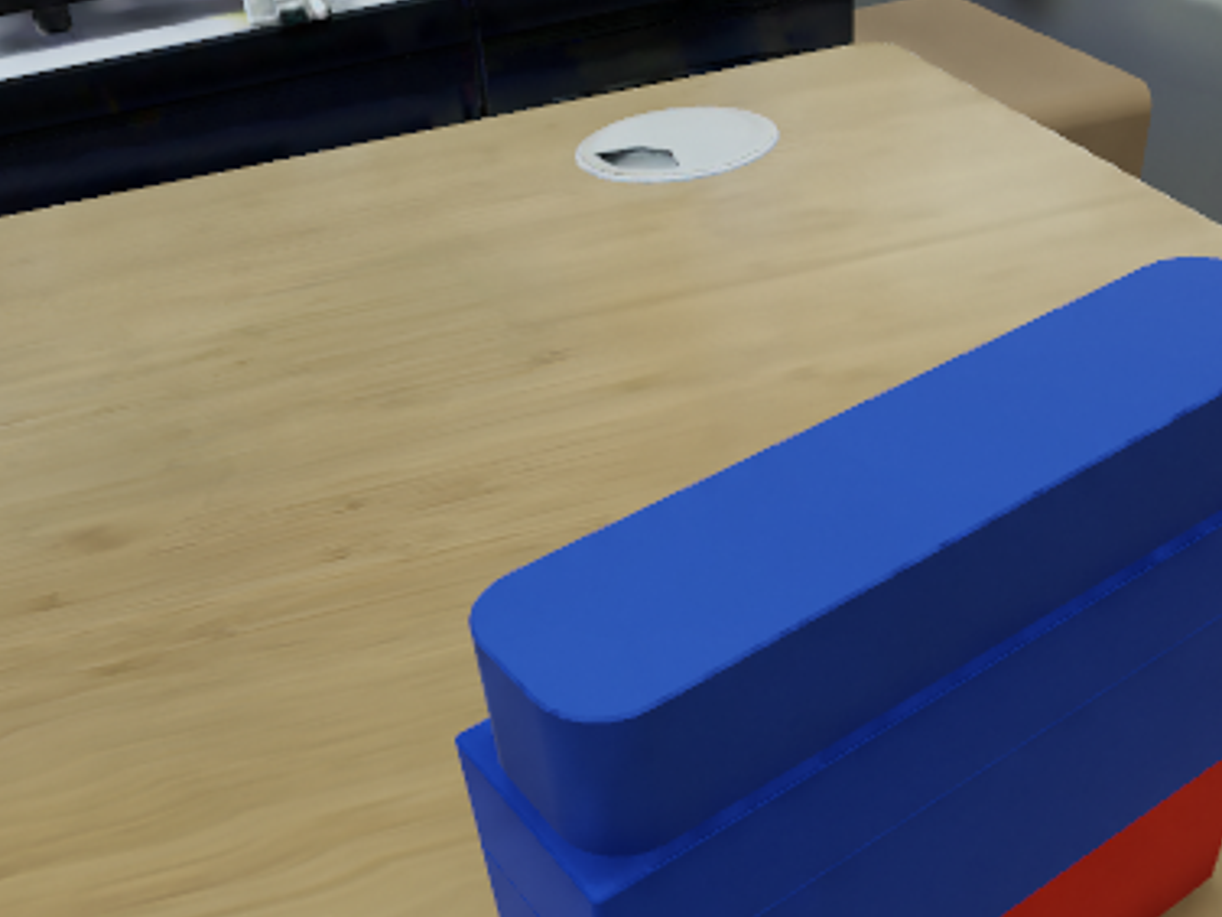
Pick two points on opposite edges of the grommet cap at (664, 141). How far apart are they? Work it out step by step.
True size ≈ 8.9 cm
Endpoints: (585, 141), (770, 141)
Apparent size = 770 − 585 = 185 px
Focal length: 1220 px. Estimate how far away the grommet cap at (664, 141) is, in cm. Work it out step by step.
Distance from the camera = focal length × true size / apparent size = 1220 × 8.9 / 185 = 58.7 cm
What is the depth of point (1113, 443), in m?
0.14
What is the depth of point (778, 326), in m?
0.42
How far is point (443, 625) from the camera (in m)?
0.32
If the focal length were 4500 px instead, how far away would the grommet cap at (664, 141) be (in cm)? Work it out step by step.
Distance from the camera = focal length × true size / apparent size = 4500 × 8.9 / 185 = 216.5 cm
